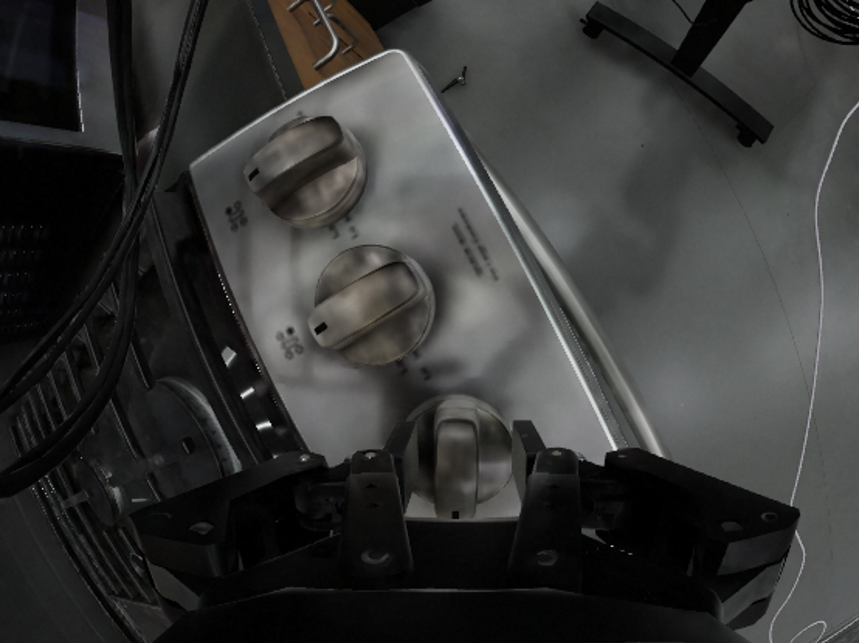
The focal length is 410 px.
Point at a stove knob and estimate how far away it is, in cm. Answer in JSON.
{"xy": [366, 315], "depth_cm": 14.1}
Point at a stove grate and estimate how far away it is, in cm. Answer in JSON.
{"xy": [171, 234], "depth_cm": 17.0}
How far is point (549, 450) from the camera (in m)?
0.110
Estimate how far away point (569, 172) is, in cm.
103.7
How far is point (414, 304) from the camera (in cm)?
16.1
